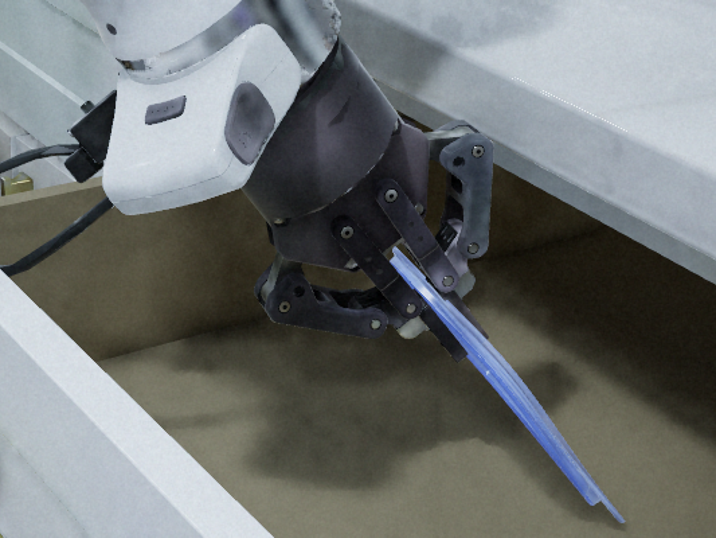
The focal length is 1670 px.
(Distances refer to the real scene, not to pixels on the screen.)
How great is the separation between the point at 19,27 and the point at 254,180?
26.63 inches

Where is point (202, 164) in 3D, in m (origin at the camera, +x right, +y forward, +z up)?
(-0.060, 0.641, 0.040)

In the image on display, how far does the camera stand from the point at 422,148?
29.47 inches

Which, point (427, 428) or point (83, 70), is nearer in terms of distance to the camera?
point (427, 428)

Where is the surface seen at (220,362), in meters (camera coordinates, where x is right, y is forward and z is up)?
(-0.077, 0.938, -0.052)

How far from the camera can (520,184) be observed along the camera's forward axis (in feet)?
3.484

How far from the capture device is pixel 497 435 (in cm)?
87.4

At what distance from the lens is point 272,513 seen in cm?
80.4

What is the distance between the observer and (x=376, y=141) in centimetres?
71.6

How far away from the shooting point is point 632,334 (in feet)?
3.218

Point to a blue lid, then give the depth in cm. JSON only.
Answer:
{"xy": [531, 410], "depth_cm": 74.8}

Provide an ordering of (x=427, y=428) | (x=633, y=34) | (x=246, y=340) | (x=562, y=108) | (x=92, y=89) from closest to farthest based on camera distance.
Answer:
(x=562, y=108)
(x=633, y=34)
(x=427, y=428)
(x=246, y=340)
(x=92, y=89)

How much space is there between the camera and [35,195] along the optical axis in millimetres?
879

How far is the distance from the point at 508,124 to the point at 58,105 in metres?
0.599

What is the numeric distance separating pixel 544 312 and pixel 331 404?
17.0 cm

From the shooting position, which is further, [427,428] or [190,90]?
[427,428]

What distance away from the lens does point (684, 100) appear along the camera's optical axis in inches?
29.05

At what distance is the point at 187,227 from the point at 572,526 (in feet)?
0.921
